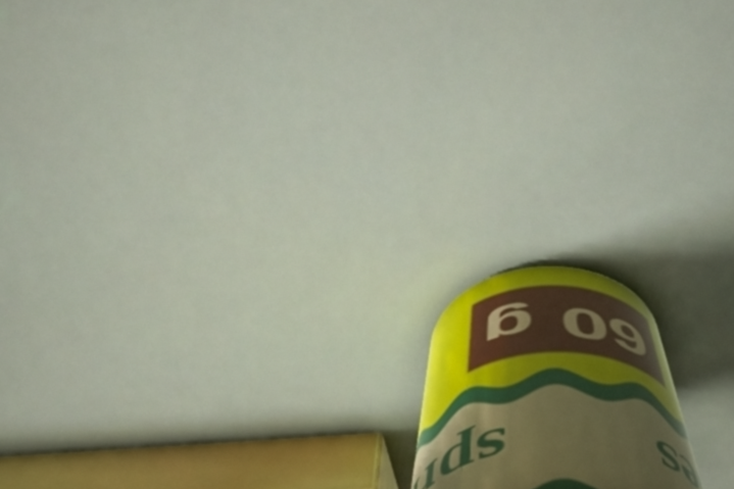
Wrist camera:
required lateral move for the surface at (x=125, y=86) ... left
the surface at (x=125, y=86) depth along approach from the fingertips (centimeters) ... 3.1
